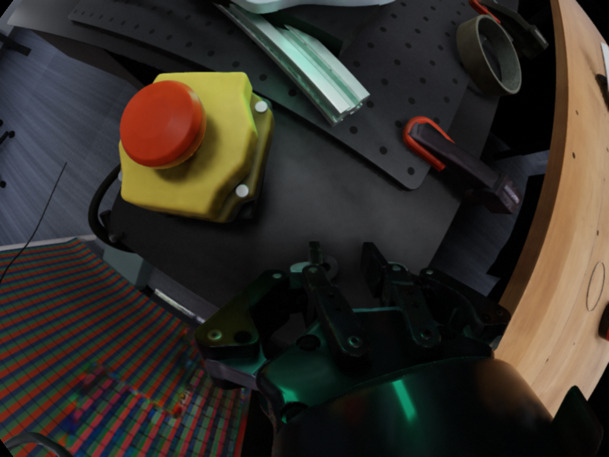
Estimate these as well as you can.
Q1. I need to line up with the tape roll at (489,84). How far sideways?
A) left 141 mm
B) right 141 mm
A1. B

Q2. Where does point (153,17) sit laterally compared with the fingertips?
A) right 164 mm
B) left 164 mm
A2. B

Q3. How much lateral travel brings the tool tip in line with point (465,132)?
A) left 120 mm
B) right 120 mm
A3. B

Q4. To get the tool pointing straight at point (455,65), which way do I go and by how much?
A) right 113 mm / down 159 mm
B) right 113 mm / up 159 mm
C) left 113 mm / up 159 mm
D) left 113 mm / down 159 mm
A4. B

Q5. What advance is still needed to bring the fingertips level with the tape roll?
A) 40 mm
B) 28 mm
A5. B

Q6. How much further along its pointing direction must the tool tip go to reach the level of point (455,65)?
A) 12 mm
B) 23 mm
C) 43 mm
A6. C

